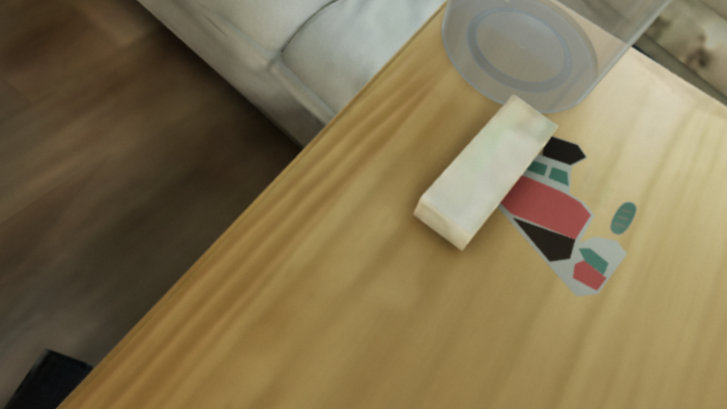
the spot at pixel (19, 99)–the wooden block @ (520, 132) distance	52.3 in
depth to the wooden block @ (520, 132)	10.7 in
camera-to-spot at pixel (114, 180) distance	51.2 in
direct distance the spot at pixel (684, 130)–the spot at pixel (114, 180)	46.4 in
